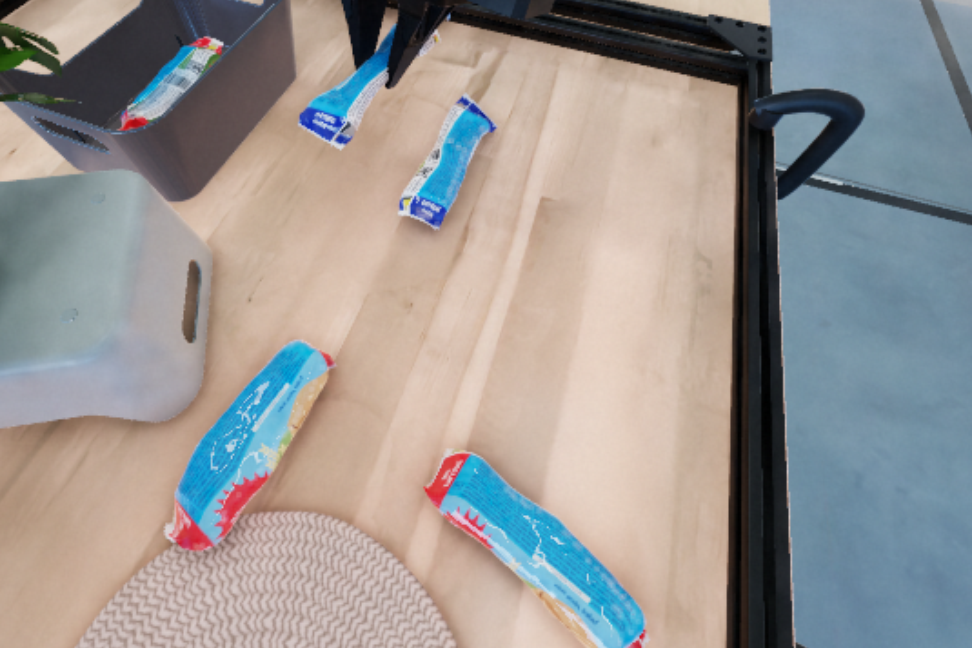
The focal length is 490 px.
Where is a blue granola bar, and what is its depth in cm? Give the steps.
Position in the image: (466, 478)
Edges: (521, 579), (570, 531)
Size in pixels = √((570 − 521)² + (579 − 531)²) = 69 px
Real size ≈ 3.3 cm
Distance = focal length × real size ÷ size in pixels = 490 × 3.3 ÷ 69 = 23.4 cm
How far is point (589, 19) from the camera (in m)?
0.511
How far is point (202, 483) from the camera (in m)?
0.249
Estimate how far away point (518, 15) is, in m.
0.250
